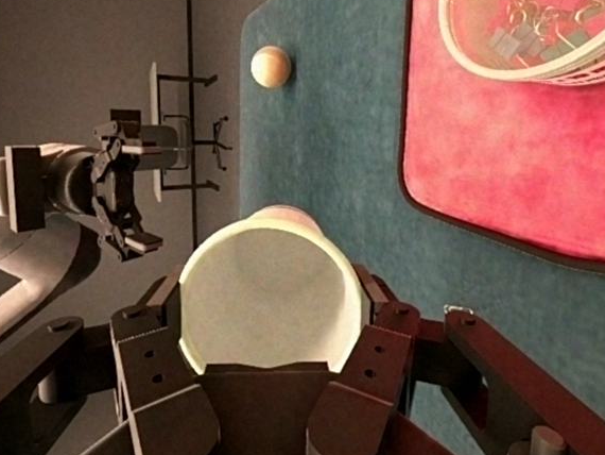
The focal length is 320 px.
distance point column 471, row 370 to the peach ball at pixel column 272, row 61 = 0.482m
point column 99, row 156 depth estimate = 0.337m
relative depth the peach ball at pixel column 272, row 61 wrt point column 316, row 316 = 0.281m
